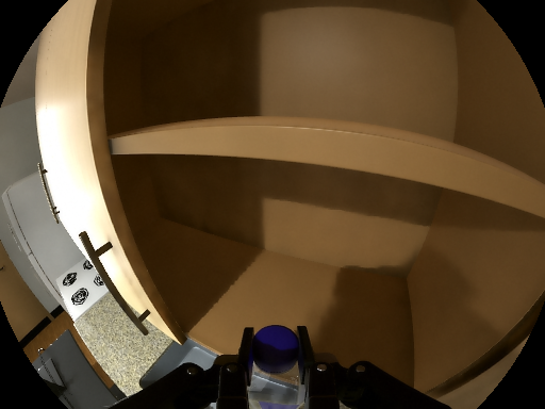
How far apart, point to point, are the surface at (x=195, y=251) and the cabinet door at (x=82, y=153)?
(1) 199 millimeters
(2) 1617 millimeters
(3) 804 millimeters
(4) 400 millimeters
4
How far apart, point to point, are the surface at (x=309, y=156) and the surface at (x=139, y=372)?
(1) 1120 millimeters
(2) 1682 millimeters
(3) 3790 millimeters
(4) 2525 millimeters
1
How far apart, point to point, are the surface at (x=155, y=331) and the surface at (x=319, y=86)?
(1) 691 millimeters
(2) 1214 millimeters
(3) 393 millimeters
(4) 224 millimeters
2
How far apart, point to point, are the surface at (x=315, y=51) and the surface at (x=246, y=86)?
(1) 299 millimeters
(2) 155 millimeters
2
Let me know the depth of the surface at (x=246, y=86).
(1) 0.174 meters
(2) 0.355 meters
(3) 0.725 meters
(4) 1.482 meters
2
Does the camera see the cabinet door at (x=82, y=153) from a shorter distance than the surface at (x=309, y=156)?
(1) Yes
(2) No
2
